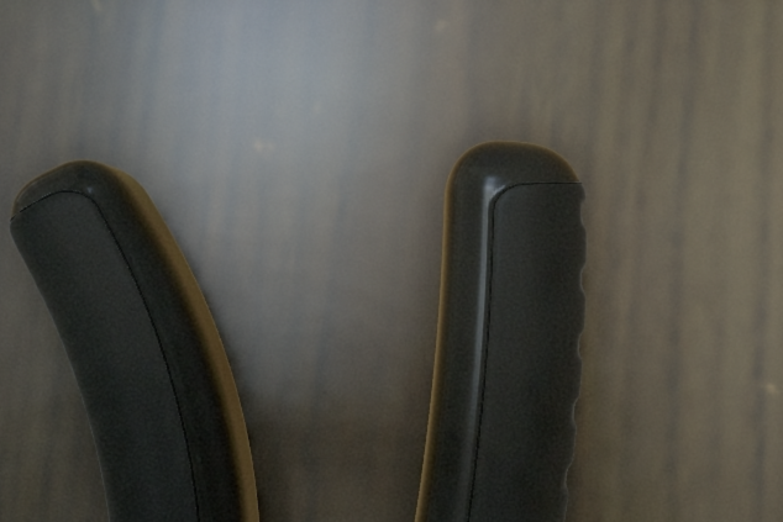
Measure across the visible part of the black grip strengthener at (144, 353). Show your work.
True span: about 2.1 cm
Opposite edges: (75, 376), (217, 329)
Span in the image = sqrt((217 - 75)^2 + (376 - 329)^2) = 150 px
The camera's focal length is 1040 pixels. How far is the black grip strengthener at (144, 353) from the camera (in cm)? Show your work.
Distance from the camera = focal length * true span / span in the image = 1040 * 2.1 / 150 = 14.6 cm
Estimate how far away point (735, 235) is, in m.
0.166
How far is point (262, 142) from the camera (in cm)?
16.5
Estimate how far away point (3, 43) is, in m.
0.165
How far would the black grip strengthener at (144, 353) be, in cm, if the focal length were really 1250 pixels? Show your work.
Distance from the camera = focal length * true span / span in the image = 1250 * 2.1 / 150 = 17.5 cm
